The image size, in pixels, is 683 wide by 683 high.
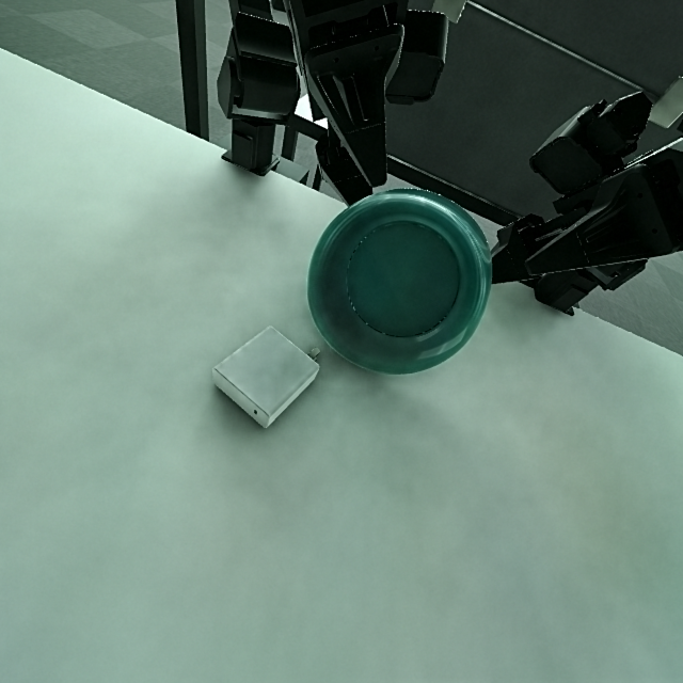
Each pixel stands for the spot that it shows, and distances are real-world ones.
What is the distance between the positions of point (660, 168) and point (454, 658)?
339 millimetres

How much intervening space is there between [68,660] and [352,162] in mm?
391

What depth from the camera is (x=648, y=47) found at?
46.6 cm

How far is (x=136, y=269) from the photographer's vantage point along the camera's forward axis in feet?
0.989

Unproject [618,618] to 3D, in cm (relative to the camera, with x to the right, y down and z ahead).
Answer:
(21.5, 21.5, 24.8)

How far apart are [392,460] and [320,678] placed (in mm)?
137

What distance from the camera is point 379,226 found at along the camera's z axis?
0.929 feet

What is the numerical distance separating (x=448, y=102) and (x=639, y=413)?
0.576 m

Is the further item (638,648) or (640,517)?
(640,517)

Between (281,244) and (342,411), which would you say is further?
(281,244)

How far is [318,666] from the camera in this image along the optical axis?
0.184m

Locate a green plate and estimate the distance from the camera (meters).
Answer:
(395, 274), 0.287 meters

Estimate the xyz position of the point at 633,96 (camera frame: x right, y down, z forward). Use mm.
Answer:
(203, -170, 222)

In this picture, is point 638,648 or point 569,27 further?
point 569,27

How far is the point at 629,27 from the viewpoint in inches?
18.00

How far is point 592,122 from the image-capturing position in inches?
9.21

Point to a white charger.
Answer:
(266, 387)

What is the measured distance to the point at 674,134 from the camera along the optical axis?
526 millimetres

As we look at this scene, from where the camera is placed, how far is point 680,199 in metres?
0.191
